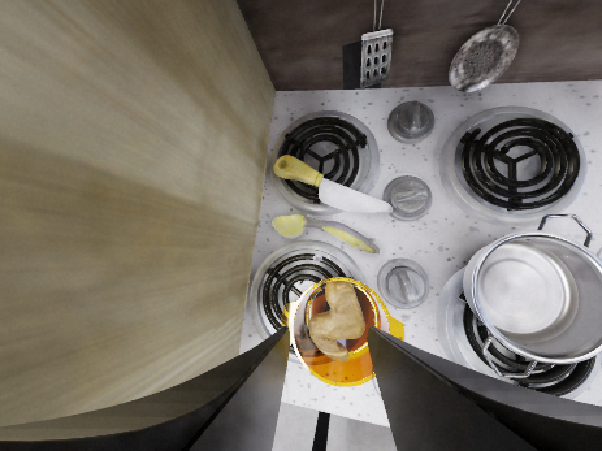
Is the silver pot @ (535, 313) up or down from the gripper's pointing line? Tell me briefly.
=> The gripper should go down.
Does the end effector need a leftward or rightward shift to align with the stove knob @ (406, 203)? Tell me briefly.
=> Right.
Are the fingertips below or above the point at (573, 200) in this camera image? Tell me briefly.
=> In the camera image, the fingertips are below the point at (573, 200).
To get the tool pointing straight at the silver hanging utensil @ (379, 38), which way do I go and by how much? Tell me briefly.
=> I'd say 2.0 inches to the right and 6.8 inches up.
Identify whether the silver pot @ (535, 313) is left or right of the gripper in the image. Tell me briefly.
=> My answer: right.
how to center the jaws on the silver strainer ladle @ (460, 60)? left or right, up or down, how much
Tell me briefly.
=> Jog 5.3 inches to the right and 6.2 inches up.
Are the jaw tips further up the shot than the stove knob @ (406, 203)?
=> No.
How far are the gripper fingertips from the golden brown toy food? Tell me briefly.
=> The golden brown toy food is 3.4 inches away.
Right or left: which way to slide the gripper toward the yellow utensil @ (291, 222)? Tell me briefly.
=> It's left for the yellow utensil @ (291, 222).
